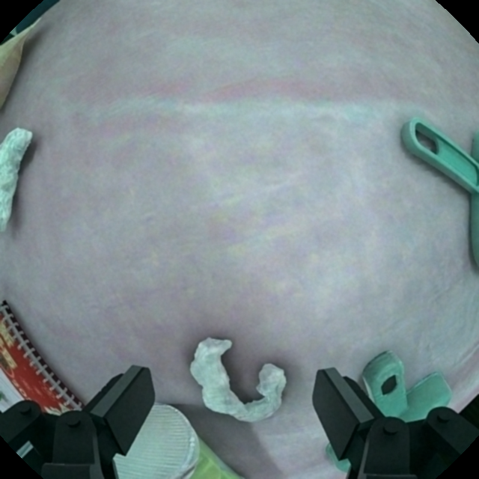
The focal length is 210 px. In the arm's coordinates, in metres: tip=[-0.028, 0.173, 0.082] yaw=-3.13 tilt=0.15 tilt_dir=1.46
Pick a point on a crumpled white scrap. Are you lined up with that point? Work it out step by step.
Crumpled white scrap: at (213, 349)
Going straight down, the gripper lands at: (234, 354)
Gap right in the picture ~ -0.010 m
Gap up in the picture ~ 0.010 m
Picture right, in the arm's axes = (cos(yaw), sin(yaw)) = (cos(-3.13), sin(-3.13)) = (-1.000, -0.012)
Picture up, in the arm's axes = (-sin(yaw), cos(yaw)) = (0.012, -1.000)
Move = gap right * picture right + gap up * picture up = -0.010 * (-1.000, -0.012) + 0.010 * (0.012, -1.000) = (0.010, -0.010) m
Target = tip + move = (-0.028, 0.173) + (0.010, -0.010) = (-0.018, 0.163) m
Distance to move = sqrt(0.010**2 + (-0.010)**2) = 0.014 m
Lined up (within 0.02 m)? 0.014 < 0.02, so yes
